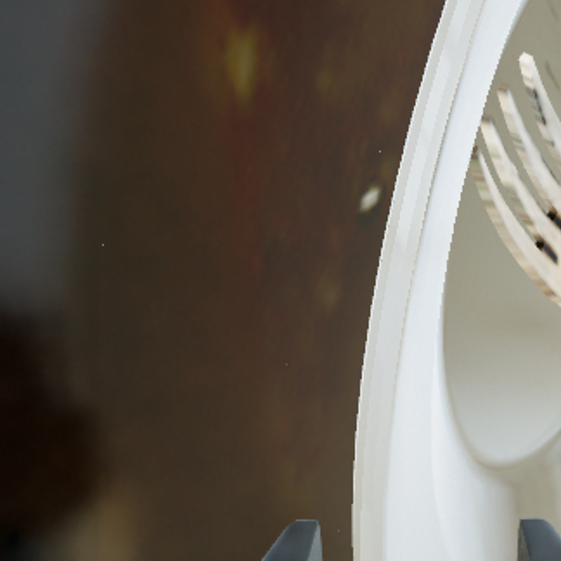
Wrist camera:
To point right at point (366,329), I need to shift 8 mm left and 5 mm up.
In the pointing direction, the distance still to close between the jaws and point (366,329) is 40 mm.
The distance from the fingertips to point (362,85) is 60 mm.
